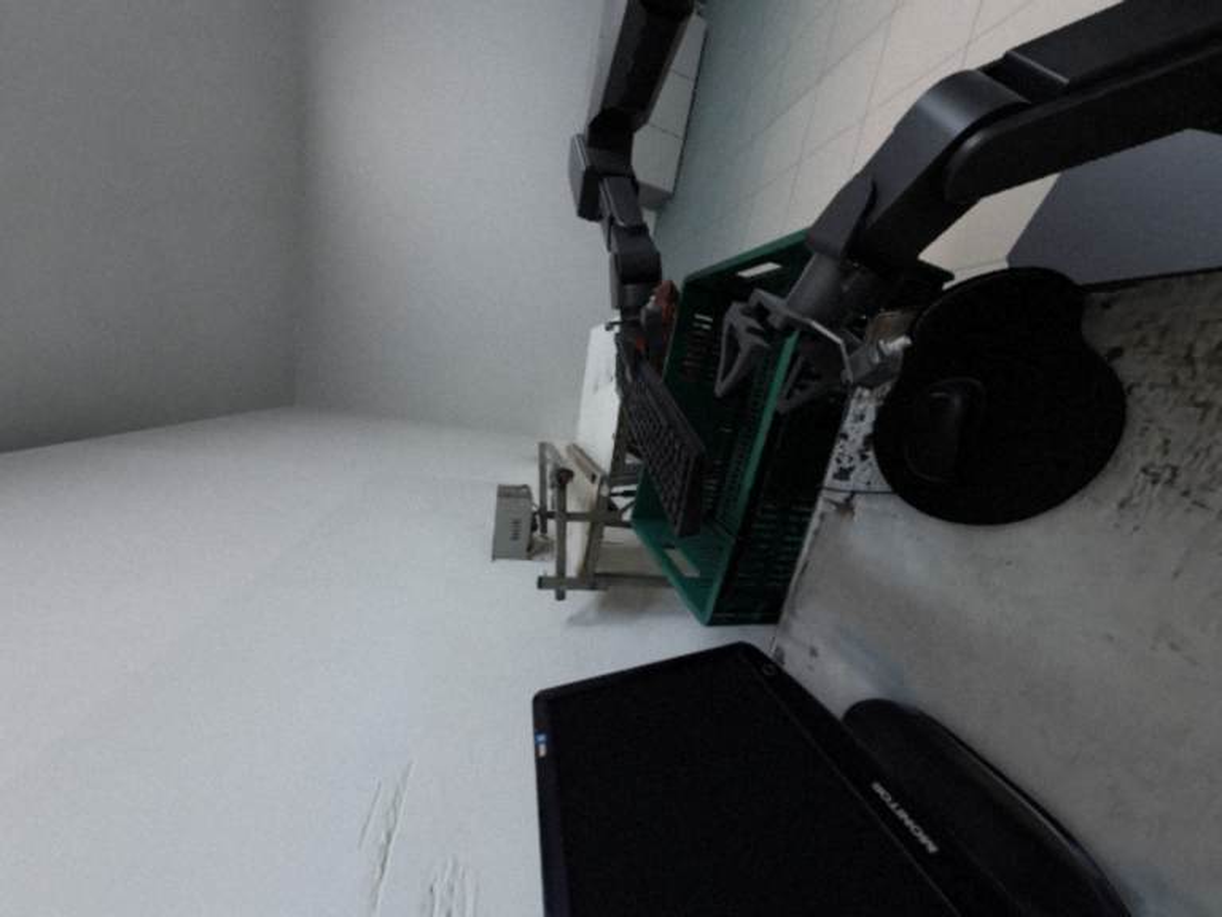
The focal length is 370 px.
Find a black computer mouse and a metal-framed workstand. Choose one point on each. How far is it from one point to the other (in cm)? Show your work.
Black computer mouse: at (937, 444), depth ≈ 36.4 cm
Metal-framed workstand: at (517, 521), depth ≈ 124.9 cm
Offset across the image ≈ 67.6 cm
Depth offset = 124.9 - 36.4 = 88.5 cm
Straight-line distance = √(offset across the image² + depth offset²) = √(67.6² + 88.5²) = 111.4 cm
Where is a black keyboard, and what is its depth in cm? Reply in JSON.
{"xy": [673, 467], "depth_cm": 46.4}
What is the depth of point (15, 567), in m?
0.837
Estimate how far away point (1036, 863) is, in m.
0.282
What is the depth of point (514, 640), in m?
0.898
